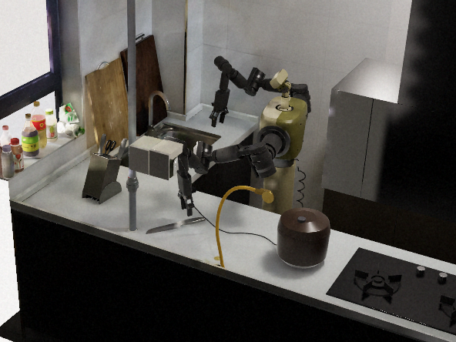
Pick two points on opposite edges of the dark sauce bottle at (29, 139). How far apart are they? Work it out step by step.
Real span ≈ 19.6 cm
Endpoints: (28, 118), (31, 157)
Span in pixels = √((31 - 28)² + (157 - 118)²) = 39 px
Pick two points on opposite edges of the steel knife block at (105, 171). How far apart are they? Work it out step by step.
Real span ≈ 24.0 cm
Endpoints: (98, 203), (110, 155)
Span in pixels = √((110 - 98)² + (203 - 155)²) = 49 px
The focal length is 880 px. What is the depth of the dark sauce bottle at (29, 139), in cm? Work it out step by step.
Distance = focal length × real span / span in pixels = 880 × 19.6 / 39 = 442.3 cm
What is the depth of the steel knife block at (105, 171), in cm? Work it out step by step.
Distance = focal length × real span / span in pixels = 880 × 24.0 / 49 = 431.0 cm
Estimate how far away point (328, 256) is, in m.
3.982
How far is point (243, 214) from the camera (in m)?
4.270
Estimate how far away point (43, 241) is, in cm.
423.8
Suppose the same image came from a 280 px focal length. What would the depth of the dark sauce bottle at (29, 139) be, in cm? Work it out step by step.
Distance = focal length × real span / span in pixels = 280 × 19.6 / 39 = 140.7 cm
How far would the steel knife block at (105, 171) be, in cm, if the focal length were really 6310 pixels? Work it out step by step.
Distance = focal length × real span / span in pixels = 6310 × 24.0 / 49 = 3090.6 cm
